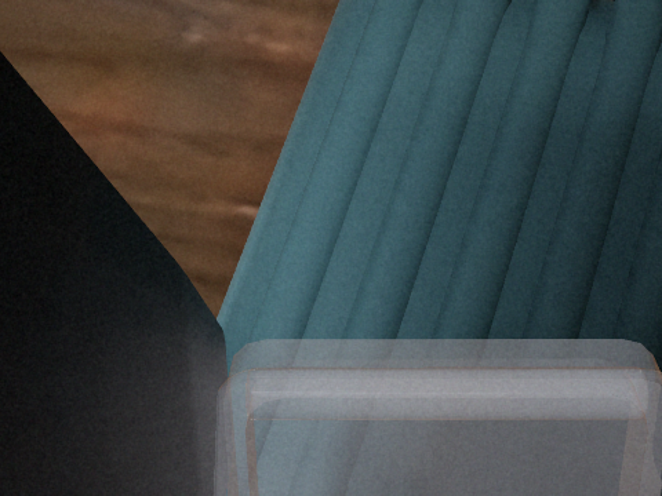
1. What is the Euclidean distance between the spot at pixel <15, 53> and the spot at pixel <208, 214>?
[A] 24 millimetres
[B] 7 millimetres
[C] 13 millimetres
[D] 45 millimetres
D
2. For my depth test, please say which of the spot at pixel <306, 26> and the spot at pixel <600, 15> is the farther object.
[A] the spot at pixel <600, 15>
[B] the spot at pixel <306, 26>
B
3. Which one is closer up, the spot at pixel <208, 214> or the spot at pixel <414, 10>?
[A] the spot at pixel <414, 10>
[B] the spot at pixel <208, 214>
A
4. What depth does the camera see the spot at pixel <346, 22> at?
[A] 131 millimetres
[B] 67 millimetres
[C] 18 millimetres
[D] 35 millimetres
A
5. Work out how far the spot at pixel <15, 53> is from the camera's viewpoint.
[A] 600 millimetres
[B] 1098 millimetres
[C] 328 millimetres
[D] 179 millimetres
D
6. In the actual world, the spot at pixel <600, 15> is how far from the spot at pixel <306, 26>?
[A] 26 millimetres
[B] 64 millimetres
[C] 41 millimetres
B
